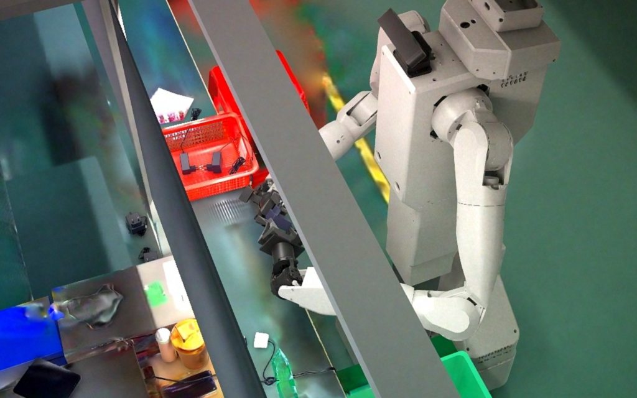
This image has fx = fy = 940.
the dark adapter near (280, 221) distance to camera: 2.53 m.
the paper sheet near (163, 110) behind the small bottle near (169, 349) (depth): 0.75 m.
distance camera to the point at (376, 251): 1.56 m.
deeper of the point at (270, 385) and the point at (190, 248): The point at (270, 385).
